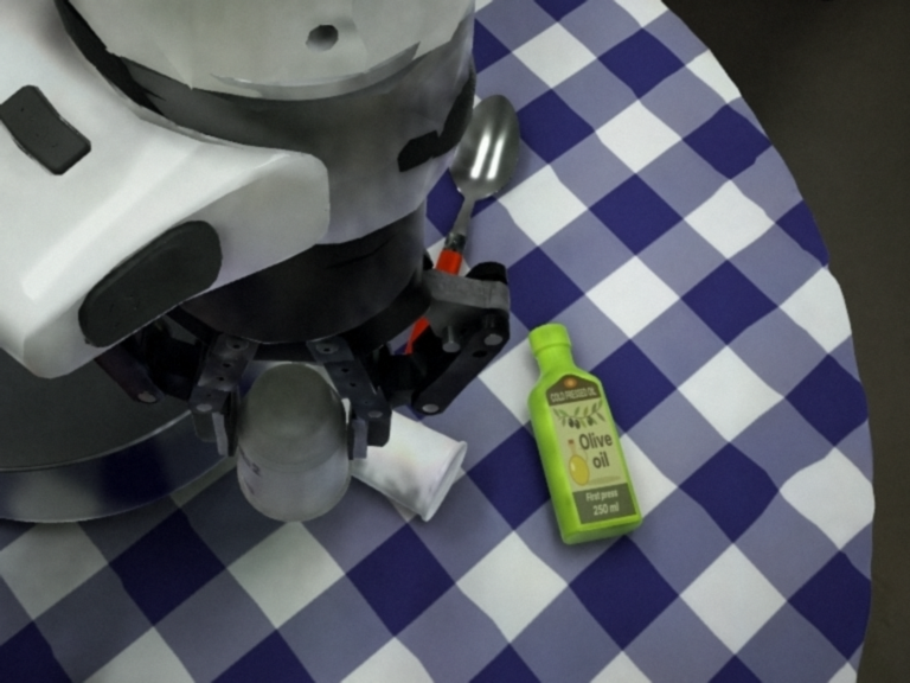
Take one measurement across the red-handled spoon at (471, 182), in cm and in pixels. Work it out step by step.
Real span ≈ 3.1 cm
Opposite edges: (449, 173), (495, 193)
Apparent span = √((495 − 449)² + (193 − 173)²) = 50 px
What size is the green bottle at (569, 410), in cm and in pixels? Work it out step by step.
Real span ≈ 12.2 cm
Opposite edges: (546, 325), (604, 538)
Apparent span = √((604 − 546)² + (538 − 325)²) = 221 px
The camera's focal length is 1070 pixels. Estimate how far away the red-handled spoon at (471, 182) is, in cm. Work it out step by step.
Depth = focal length × real span ÷ apparent span = 1070 × 3.1 ÷ 50 = 66.3 cm
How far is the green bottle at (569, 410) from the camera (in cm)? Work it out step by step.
Depth = focal length × real span ÷ apparent span = 1070 × 12.2 ÷ 221 = 59.1 cm
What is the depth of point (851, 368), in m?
0.642
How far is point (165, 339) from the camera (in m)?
0.356
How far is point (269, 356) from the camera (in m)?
0.333
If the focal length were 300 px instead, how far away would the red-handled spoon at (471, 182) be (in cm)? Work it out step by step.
Depth = focal length × real span ÷ apparent span = 300 × 3.1 ÷ 50 = 18.6 cm
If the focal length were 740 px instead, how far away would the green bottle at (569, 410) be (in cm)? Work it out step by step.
Depth = focal length × real span ÷ apparent span = 740 × 12.2 ÷ 221 = 40.9 cm
